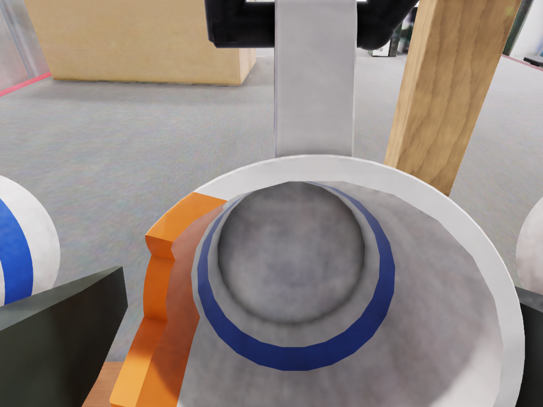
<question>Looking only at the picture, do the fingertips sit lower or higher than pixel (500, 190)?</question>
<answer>Lower</answer>
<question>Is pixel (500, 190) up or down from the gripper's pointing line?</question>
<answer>Down</answer>
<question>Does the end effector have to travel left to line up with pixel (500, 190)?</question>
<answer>Nope</answer>
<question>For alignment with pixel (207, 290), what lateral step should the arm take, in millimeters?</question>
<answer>19mm left</answer>
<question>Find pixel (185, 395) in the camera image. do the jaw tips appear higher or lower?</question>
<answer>Higher</answer>
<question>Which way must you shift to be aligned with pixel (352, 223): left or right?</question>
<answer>Right</answer>
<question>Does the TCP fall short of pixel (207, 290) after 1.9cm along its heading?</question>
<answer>Nope</answer>
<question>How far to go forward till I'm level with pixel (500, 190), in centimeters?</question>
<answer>31.7cm</answer>
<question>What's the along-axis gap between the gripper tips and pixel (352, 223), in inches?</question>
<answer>1.0in</answer>
